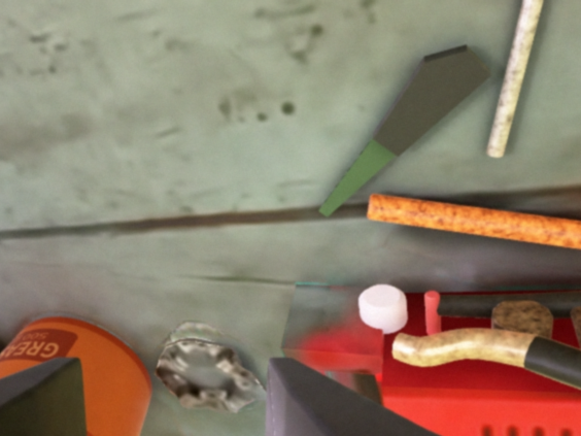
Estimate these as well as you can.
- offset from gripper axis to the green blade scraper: Right 8.9 cm / up 1.5 cm
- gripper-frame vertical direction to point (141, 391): Down
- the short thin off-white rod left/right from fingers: Right 11.5 cm
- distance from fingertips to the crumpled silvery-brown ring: 31.0 cm
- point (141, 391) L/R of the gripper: Left
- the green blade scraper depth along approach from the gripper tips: 17.8 cm
